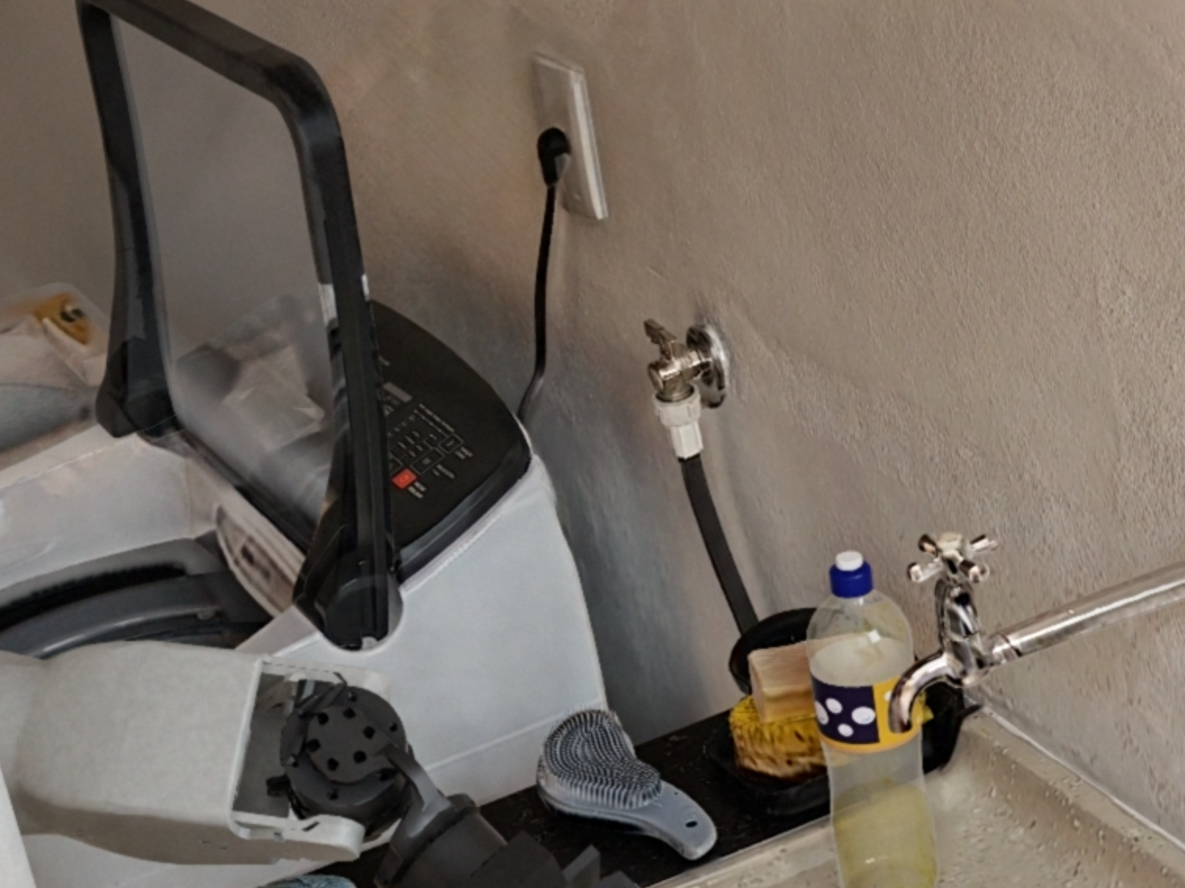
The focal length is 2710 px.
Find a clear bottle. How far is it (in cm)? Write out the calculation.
Pixel: (879, 644)
Edge pixels: (825, 757), (920, 745)
Size in pixels = √((920 - 825)² + (757 - 745)²) = 96 px
True size ≈ 5.5 cm
Distance = focal length × true size / size in pixels = 2710 × 5.5 / 96 = 155.3 cm
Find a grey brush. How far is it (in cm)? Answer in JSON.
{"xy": [574, 763], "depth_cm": 172.5}
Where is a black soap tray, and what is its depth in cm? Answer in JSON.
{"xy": [788, 798], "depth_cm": 167.5}
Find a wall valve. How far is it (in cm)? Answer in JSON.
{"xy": [682, 365], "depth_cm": 187.9}
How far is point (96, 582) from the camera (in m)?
2.422
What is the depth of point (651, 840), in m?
1.689
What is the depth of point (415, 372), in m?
2.148
